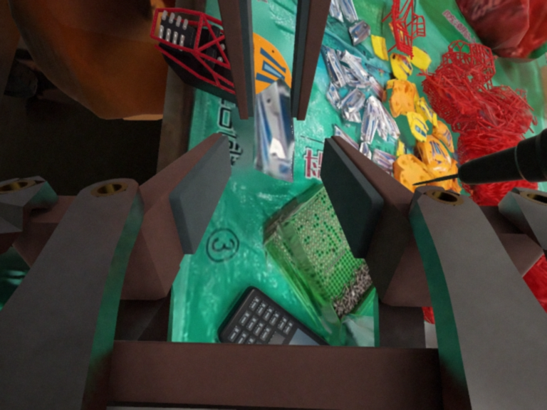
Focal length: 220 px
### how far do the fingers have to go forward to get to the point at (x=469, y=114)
28.6 cm.

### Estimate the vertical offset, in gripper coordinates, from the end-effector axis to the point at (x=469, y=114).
2.5 cm down.

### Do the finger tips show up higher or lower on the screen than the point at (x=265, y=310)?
Higher.

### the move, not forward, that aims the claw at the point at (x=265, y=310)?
0.9 cm to the left, 15.5 cm down.

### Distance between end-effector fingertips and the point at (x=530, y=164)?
17.5 cm.

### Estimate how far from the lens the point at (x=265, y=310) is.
20.3 cm.

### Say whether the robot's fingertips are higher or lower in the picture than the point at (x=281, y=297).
Higher.

